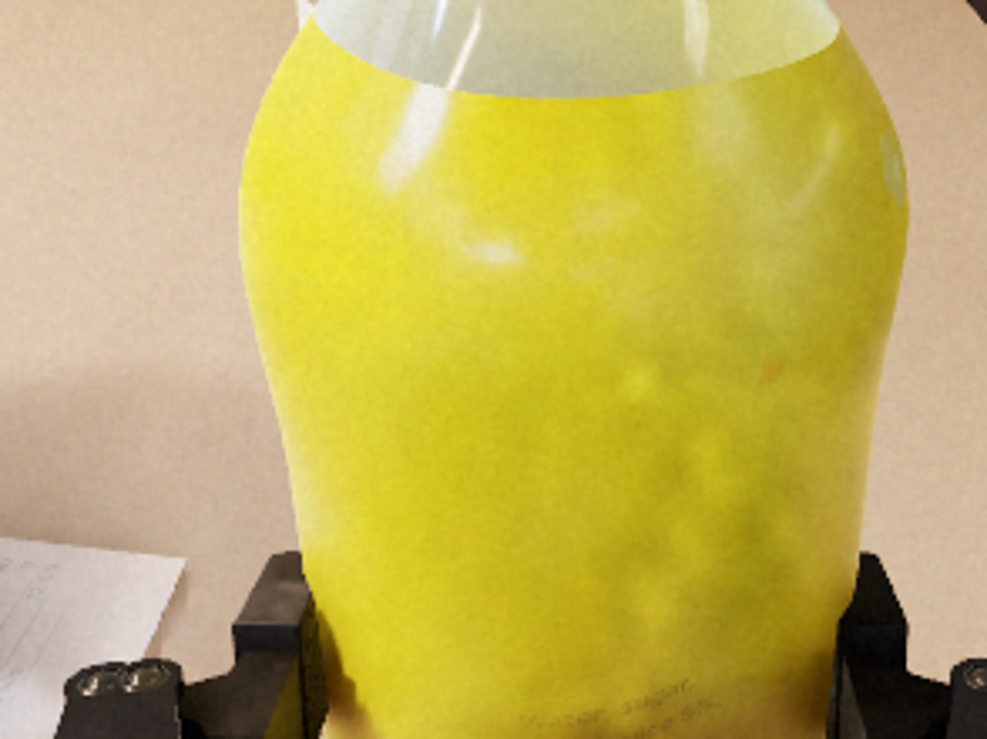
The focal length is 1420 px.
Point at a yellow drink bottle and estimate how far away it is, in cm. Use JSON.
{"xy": [488, 132], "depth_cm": 11.7}
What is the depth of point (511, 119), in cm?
11.7
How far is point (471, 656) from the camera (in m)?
0.135
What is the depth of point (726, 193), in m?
0.120
